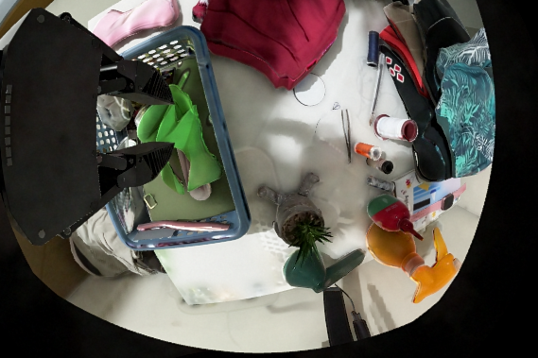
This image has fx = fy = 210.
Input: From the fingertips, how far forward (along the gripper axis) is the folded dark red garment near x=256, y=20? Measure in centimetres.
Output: The folded dark red garment near x=256, y=20 is 10.0 centimetres ahead.
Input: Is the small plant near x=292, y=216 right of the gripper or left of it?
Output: Right, no doubt.
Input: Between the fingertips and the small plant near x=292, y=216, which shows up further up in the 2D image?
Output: In the 2D image, the fingertips appear further up.
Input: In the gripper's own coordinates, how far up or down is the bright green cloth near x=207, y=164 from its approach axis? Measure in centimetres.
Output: The gripper's vertical error to the bright green cloth near x=207, y=164, expressed in its own frame, is 5.4 centimetres down.
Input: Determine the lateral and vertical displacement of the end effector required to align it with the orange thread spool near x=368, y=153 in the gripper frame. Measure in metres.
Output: The alignment correction needed for the orange thread spool near x=368, y=153 in the end effector's frame is 0.241 metres to the right and 0.039 metres down.
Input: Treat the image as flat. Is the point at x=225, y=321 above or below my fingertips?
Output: In the image, the point at x=225, y=321 is below the fingertips.
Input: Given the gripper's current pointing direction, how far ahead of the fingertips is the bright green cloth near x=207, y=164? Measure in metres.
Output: 0.081 metres in the pointing direction.
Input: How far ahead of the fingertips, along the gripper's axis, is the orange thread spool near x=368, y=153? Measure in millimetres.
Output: The orange thread spool near x=368, y=153: 105 millimetres.
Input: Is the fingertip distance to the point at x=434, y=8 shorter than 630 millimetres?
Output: yes
